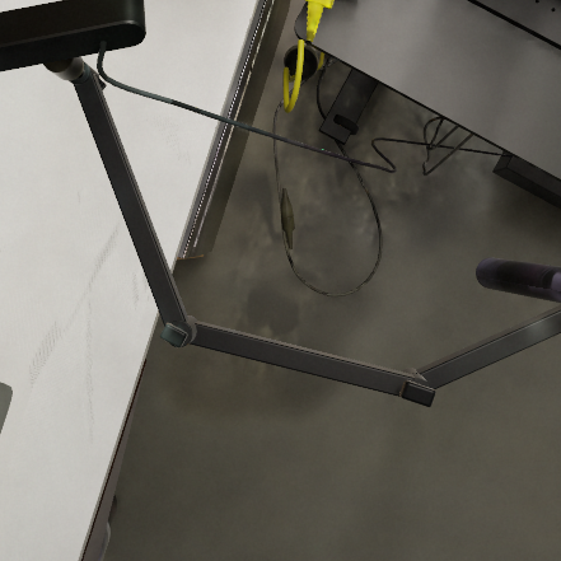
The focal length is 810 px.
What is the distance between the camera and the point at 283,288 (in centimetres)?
198.8

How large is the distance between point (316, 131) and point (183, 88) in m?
0.911

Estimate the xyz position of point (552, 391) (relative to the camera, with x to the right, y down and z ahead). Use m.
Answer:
(0.656, 0.264, 1.996)

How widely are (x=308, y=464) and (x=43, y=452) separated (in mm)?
993

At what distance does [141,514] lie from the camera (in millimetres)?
2012

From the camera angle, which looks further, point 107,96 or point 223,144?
point 223,144

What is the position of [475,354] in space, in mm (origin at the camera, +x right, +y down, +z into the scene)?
(184, 69, 779)

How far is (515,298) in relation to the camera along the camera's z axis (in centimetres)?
198.7

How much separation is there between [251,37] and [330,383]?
3.452 feet

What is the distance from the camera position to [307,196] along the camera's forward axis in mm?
1979

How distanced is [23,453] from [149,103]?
0.504 m

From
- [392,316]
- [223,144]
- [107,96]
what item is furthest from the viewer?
[392,316]

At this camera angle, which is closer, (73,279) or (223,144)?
(73,279)

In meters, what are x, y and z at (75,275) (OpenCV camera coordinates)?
(-0.280, -0.008, 1.105)

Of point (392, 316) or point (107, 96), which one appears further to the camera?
point (392, 316)

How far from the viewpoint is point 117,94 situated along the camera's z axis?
3.592 feet

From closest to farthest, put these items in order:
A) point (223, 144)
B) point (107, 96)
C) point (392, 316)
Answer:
point (107, 96) < point (223, 144) < point (392, 316)

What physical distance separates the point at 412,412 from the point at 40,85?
4.131ft

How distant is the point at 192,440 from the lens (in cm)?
200.4

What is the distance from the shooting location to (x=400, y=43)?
1.125 meters

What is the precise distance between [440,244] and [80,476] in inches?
45.02

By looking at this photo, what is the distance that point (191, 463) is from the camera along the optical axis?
2007mm

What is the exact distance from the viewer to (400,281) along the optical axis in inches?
78.21
